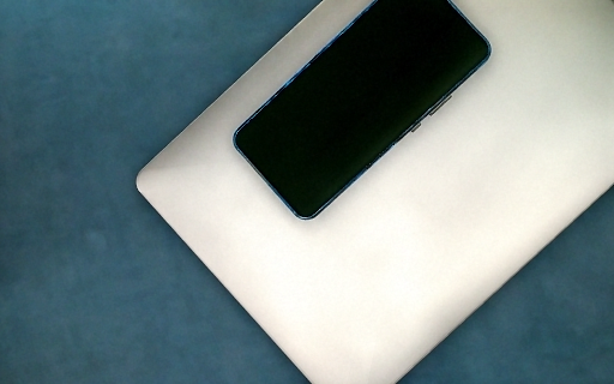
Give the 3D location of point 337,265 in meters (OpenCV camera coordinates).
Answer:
(0.019, 0.047, 0.553)

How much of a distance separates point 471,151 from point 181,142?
0.610 feet

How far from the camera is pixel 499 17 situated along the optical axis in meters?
0.547

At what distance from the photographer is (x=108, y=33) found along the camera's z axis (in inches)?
22.74

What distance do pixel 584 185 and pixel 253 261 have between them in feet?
0.700

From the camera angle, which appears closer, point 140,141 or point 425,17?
point 425,17

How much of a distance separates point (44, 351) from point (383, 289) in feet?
0.754

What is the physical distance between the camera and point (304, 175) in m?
0.546

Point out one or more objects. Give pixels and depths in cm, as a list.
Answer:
- black smartphone [351,79]: 54.5 cm

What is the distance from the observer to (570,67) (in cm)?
54.3

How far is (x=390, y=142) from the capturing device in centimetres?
54.2

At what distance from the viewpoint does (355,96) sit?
54.4cm

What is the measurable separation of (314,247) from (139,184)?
0.399ft

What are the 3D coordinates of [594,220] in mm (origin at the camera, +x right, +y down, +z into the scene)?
(184, 18, 557)

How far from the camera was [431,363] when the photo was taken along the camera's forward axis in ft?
1.850

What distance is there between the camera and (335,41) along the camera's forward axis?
21.50 inches
